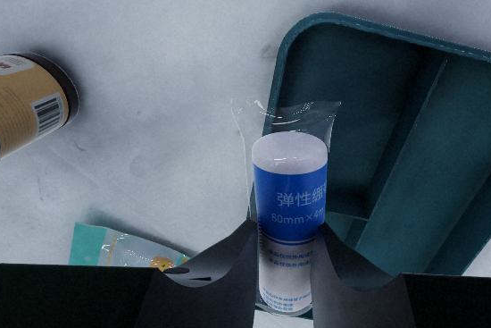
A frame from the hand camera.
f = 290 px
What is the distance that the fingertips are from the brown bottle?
Estimated at 14.2 centimetres.
